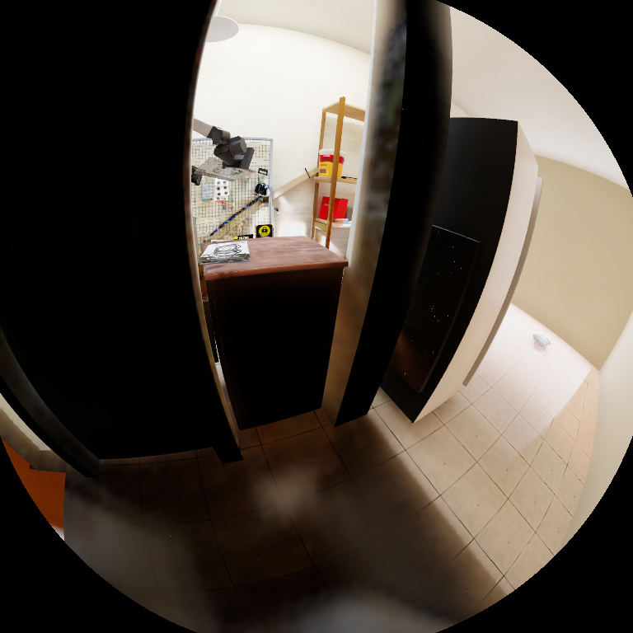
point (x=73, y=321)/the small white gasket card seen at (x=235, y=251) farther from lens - the small white gasket card seen at (x=235, y=251)
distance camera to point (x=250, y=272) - 67.7 centimeters
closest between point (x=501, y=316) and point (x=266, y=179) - point (x=501, y=316)
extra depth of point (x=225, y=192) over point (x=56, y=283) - 105.3 centimeters
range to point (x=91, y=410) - 55.5 centimeters
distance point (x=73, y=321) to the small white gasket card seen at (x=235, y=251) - 60.2 centimeters
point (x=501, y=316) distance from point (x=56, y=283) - 190.6 centimeters
